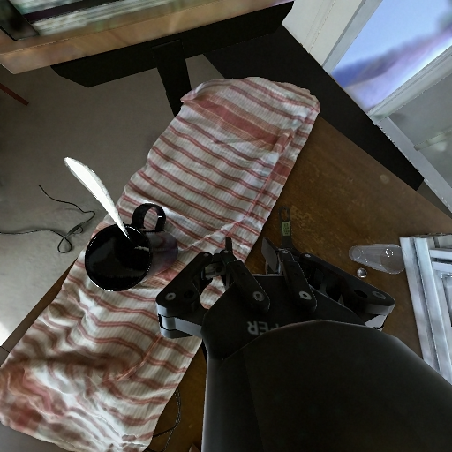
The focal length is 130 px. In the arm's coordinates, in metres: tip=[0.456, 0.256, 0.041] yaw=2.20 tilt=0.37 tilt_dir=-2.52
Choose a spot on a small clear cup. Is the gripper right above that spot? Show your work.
Small clear cup: pixel (386, 261)
Spot straight below the gripper: (236, 239)
Gap right in the picture ≈ 0.282 m
Gap up in the picture ≈ -0.036 m
Picture right, in the arm's axes = (cos(yaw), sin(yaw)) = (cos(2.20), sin(2.20)) = (-0.589, 0.808)
Picture up, in the arm's axes = (-sin(yaw), cos(yaw)) = (-0.808, -0.589)
Move = gap right · picture right + gap up · picture up = 0.282 · (-0.589, 0.808) + (-0.036) · (-0.808, -0.589) = (-0.137, 0.249) m
Goal = tip + move = (0.456, 0.256) + (-0.137, 0.249) = (0.319, 0.505) m
Length of the move = √((-0.137)² + 0.249²) = 0.284 m
Lined up (within 0.02 m)? 0.284 ≥ 0.02, so no
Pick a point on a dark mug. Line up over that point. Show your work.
Dark mug: pixel (111, 253)
Spot straight below the gripper: (236, 239)
Gap right in the picture ≈ -0.194 m
Gap up in the picture ≈ -0.021 m
Picture right, in the arm's axes = (cos(yaw), sin(yaw)) = (cos(2.20), sin(2.20)) = (-0.589, 0.808)
Picture up, in the arm's axes = (-sin(yaw), cos(yaw)) = (-0.808, -0.589)
Move = gap right · picture right + gap up · picture up = -0.194 · (-0.589, 0.808) + (-0.021) · (-0.808, -0.589) = (0.131, -0.144) m
Goal = tip + move = (0.456, 0.256) + (0.131, -0.144) = (0.587, 0.112) m
Length of the move = √(0.131² + (-0.144)²) = 0.195 m
Already lined up (within 0.02 m)? 0.195 ≥ 0.02, so no
